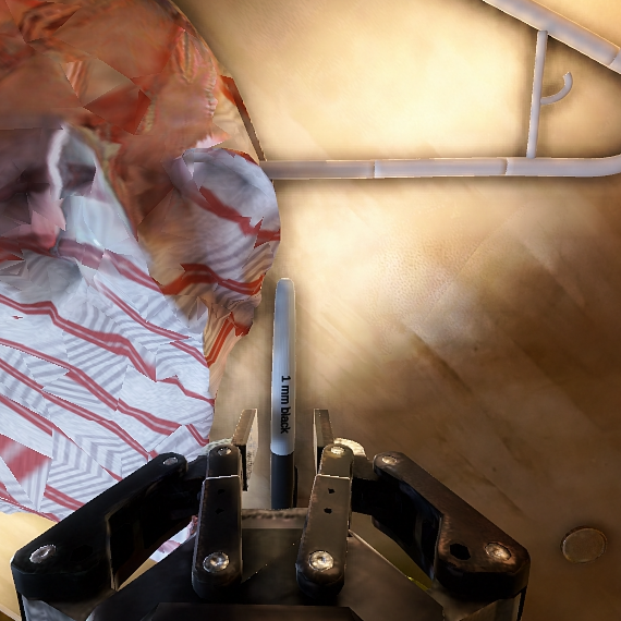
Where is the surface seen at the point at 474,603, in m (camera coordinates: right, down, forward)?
(0.040, 0.072, 0.099)

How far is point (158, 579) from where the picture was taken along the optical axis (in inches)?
3.85

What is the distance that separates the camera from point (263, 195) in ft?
0.522

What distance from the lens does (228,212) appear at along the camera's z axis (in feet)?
0.523

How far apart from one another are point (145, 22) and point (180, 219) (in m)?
0.075

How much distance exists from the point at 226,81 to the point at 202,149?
47 millimetres

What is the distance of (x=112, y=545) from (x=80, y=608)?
31 millimetres

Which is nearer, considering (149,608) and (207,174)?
(149,608)

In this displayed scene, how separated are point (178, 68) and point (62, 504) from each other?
0.729 ft

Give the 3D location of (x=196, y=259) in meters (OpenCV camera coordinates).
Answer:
(-0.046, -0.020, 0.161)

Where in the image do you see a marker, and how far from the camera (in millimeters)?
[283,358], 188 millimeters

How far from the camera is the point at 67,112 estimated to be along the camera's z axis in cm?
13.1

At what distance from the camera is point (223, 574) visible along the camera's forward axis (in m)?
0.091

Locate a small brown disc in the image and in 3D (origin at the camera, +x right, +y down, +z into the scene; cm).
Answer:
(579, 539), at (14.8, 12.6, 22.2)

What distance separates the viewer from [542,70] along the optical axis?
0.168m

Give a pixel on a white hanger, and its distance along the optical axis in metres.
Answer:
[585, 168], 0.174 metres

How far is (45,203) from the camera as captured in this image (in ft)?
0.481

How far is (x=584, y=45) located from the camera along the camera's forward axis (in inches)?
6.50

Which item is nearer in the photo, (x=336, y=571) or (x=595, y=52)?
(x=336, y=571)

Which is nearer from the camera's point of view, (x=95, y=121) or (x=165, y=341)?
(x=95, y=121)
